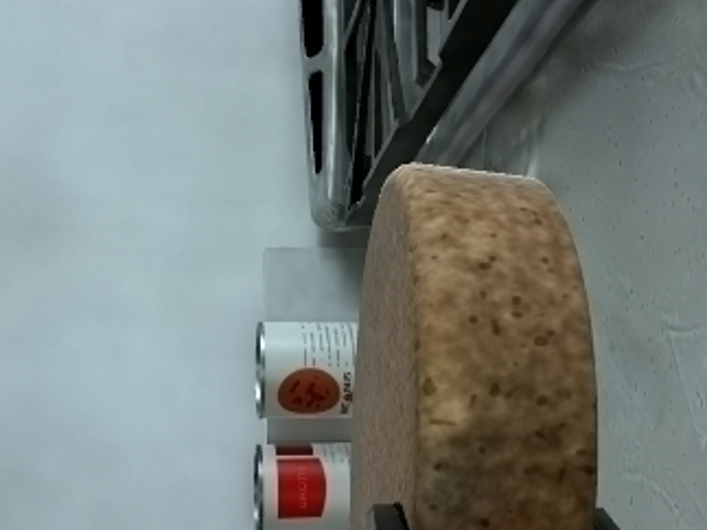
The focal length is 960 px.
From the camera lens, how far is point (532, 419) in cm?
14.8

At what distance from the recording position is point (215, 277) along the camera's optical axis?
829mm

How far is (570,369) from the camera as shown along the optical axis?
15.2 centimetres

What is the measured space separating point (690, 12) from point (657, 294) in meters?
0.092

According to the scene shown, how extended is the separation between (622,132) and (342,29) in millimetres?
464

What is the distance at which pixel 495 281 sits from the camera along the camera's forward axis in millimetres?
158

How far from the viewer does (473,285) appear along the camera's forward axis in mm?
157

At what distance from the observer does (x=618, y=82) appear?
1.217ft

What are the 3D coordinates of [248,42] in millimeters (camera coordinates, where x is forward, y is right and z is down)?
(882, -94, -197)

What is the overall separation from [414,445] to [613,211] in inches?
9.59

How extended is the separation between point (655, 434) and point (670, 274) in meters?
0.055

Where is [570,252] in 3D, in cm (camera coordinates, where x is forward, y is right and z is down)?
(16.5, 3.7, -0.2)

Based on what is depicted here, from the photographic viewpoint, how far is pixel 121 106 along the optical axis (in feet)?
2.790

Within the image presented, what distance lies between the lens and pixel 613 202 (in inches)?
14.58

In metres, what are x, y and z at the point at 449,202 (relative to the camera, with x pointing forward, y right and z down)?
(0.171, 0.017, -0.011)

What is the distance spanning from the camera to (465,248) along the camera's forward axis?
16.2 cm
